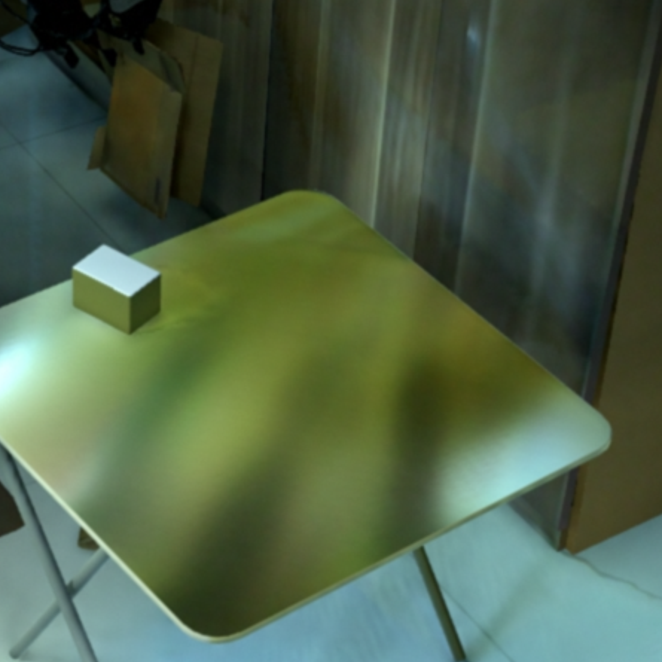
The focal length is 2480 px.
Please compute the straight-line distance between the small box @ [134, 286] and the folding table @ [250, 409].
0.23 m

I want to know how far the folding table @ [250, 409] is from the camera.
3.19 m

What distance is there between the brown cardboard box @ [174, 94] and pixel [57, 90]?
0.73 m

